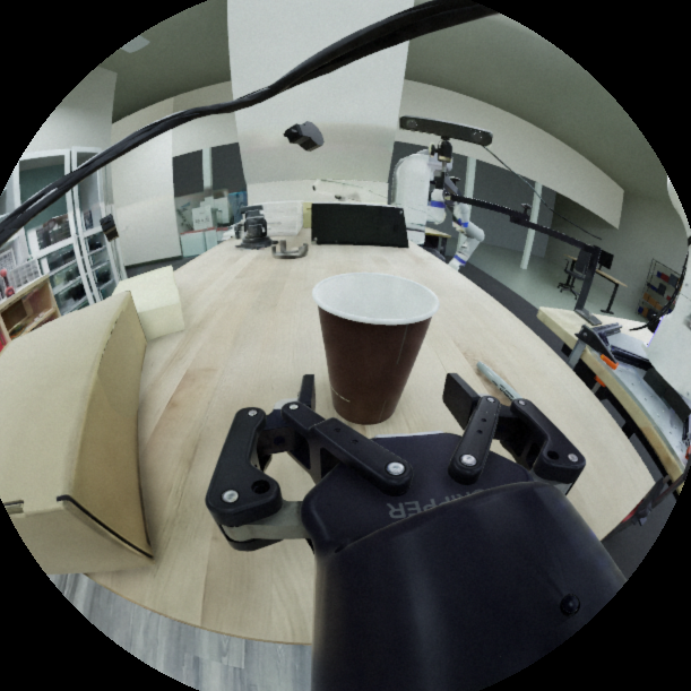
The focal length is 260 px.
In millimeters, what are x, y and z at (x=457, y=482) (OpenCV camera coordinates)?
(37, 45, 70)

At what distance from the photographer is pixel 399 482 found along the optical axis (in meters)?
0.07

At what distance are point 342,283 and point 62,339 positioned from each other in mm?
292

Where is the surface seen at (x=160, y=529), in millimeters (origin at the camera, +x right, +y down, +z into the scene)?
(-127, 128, 110)

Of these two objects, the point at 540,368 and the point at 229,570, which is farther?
the point at 540,368

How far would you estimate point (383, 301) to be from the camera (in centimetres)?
22.0

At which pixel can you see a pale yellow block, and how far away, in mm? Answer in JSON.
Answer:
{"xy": [152, 302], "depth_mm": 295}

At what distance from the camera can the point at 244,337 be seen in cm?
31.9

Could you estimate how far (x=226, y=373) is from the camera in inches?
10.11

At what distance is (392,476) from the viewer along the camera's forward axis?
0.07 meters

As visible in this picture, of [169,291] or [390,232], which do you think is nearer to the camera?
[169,291]

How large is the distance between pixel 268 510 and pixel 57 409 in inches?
6.21

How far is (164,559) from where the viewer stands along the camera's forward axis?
0.307 feet

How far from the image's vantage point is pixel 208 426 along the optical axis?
0.640ft

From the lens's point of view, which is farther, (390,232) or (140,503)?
(390,232)

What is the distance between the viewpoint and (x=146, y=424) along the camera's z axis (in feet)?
0.60

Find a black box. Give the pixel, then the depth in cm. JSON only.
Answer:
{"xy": [328, 232], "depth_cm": 78.7}

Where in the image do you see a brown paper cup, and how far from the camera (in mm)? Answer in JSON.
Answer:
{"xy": [373, 324], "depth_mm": 144}

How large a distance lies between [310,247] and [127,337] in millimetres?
678

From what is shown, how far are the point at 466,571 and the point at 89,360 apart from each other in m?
0.23
